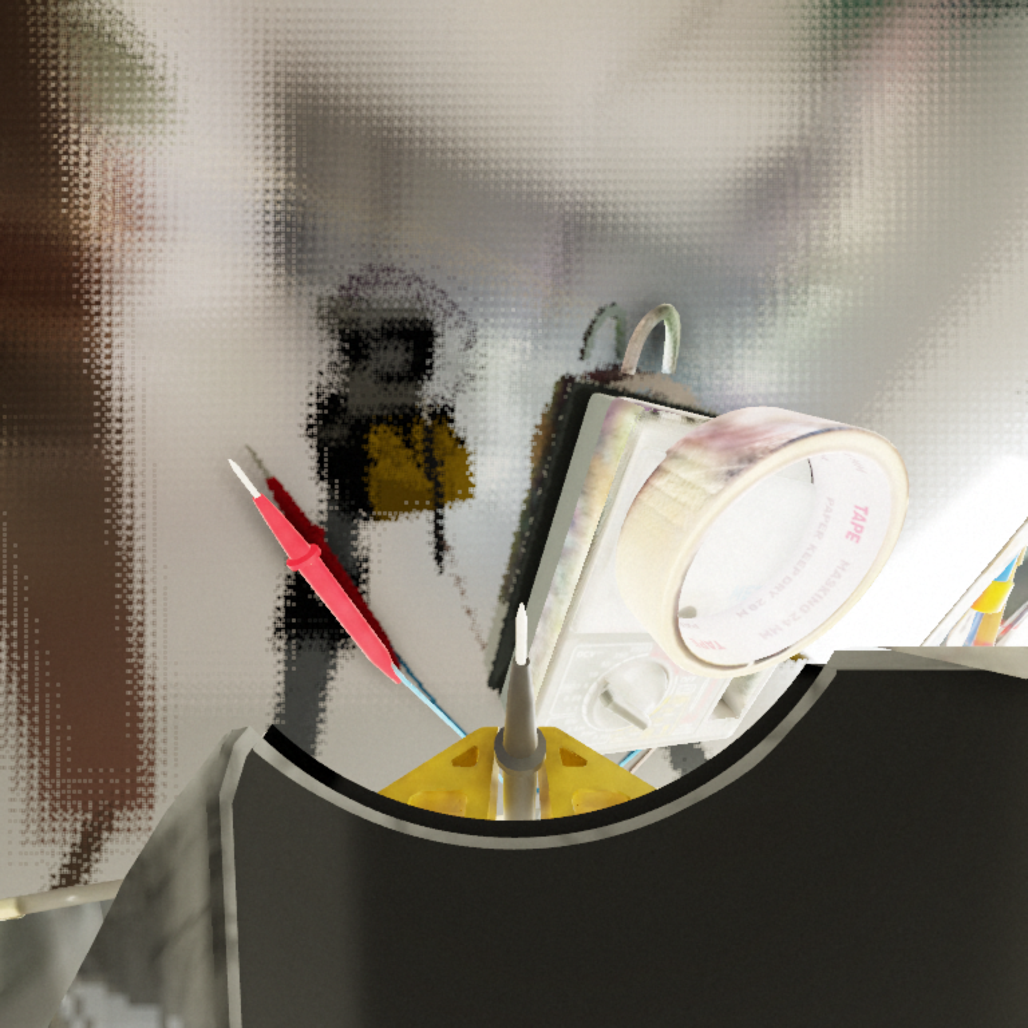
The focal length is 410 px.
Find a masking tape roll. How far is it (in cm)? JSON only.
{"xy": [719, 451], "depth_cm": 11.4}
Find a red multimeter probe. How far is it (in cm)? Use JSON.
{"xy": [292, 545], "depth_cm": 13.2}
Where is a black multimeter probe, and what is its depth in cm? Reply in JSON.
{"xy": [520, 773], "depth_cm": 8.0}
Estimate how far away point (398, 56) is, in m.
0.097
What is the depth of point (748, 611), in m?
0.164
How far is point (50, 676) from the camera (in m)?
0.138
